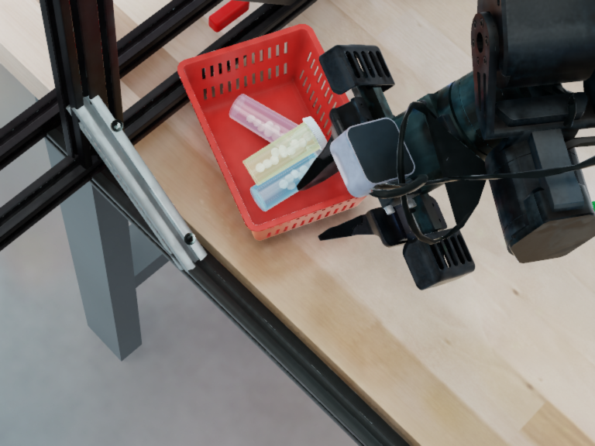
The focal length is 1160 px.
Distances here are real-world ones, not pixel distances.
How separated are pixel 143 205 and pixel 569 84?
0.383 meters

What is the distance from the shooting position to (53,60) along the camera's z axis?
2.522ft

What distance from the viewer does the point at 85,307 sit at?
5.386ft

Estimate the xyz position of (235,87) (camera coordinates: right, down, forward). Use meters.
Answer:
(-0.050, -0.109, 0.935)

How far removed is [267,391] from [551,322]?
2.846ft

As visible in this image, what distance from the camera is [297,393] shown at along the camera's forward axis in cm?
170.3

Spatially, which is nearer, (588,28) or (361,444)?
(588,28)

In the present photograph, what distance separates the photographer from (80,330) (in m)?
1.716

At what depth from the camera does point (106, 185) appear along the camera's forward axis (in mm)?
899

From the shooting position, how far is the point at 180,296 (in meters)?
1.753

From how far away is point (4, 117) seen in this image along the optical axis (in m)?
1.858

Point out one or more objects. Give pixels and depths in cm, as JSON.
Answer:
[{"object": "small yellow tube", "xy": [285, 157], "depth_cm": 87.5}, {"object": "small pink tube", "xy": [270, 132], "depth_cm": 90.8}]

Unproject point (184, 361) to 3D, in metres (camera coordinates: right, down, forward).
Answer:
(-0.168, 0.205, 1.710)

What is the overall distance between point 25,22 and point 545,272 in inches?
18.52

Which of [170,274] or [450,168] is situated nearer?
[450,168]

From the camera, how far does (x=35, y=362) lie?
1689 mm

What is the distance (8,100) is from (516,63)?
134.9 centimetres

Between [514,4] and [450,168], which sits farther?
[450,168]
